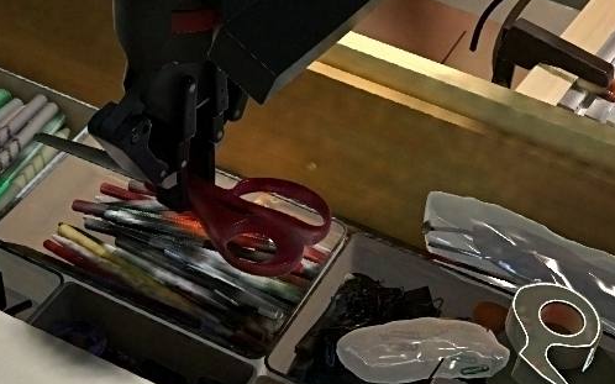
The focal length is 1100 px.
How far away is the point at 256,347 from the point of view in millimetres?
753

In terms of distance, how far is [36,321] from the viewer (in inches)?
29.53

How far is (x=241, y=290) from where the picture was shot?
0.793 meters

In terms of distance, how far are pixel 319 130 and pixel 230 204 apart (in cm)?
20.0

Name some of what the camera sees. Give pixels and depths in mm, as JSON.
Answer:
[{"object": "slim green marker", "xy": [24, 158], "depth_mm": 875}, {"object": "red-handled scissors", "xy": [221, 216], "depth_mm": 676}, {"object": "tape dispenser", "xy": [558, 341], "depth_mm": 728}, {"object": "dark pen", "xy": [236, 298], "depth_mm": 790}]

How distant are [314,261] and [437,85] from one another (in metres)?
0.160

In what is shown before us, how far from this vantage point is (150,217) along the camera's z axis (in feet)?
2.735

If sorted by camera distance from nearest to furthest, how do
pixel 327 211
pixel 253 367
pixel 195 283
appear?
1. pixel 327 211
2. pixel 253 367
3. pixel 195 283

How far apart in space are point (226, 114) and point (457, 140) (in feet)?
0.676

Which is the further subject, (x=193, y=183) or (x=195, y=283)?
(x=195, y=283)

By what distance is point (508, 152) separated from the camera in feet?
2.616

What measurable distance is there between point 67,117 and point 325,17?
43.5 centimetres

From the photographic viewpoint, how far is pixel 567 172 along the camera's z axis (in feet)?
2.571

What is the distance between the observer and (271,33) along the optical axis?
523 millimetres

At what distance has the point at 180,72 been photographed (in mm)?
615

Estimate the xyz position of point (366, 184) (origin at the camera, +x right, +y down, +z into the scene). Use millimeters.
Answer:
(47, -6, 881)

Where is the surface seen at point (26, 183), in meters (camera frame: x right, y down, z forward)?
(-0.219, -0.007, 0.865)

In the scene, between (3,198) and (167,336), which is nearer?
(167,336)
